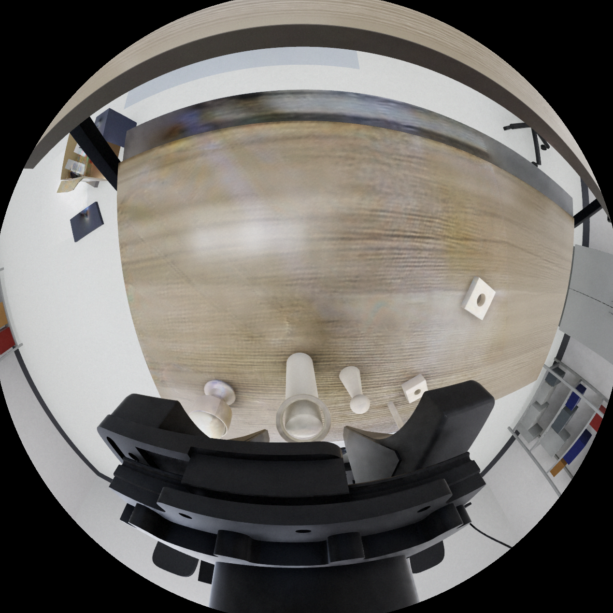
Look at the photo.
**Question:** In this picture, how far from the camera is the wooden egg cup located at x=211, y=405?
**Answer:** The distance from the camera to the wooden egg cup located at x=211, y=405 is 19.5 cm.

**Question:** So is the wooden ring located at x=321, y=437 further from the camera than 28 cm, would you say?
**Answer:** No

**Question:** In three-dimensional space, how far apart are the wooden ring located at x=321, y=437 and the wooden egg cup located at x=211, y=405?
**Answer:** From the wooden ring located at x=321, y=437 to the wooden egg cup located at x=211, y=405 it is 12.6 cm.

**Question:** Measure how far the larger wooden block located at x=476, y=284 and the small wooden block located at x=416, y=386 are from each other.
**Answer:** The small wooden block located at x=416, y=386 lies at a distance from the larger wooden block located at x=476, y=284 of about 14.7 cm.

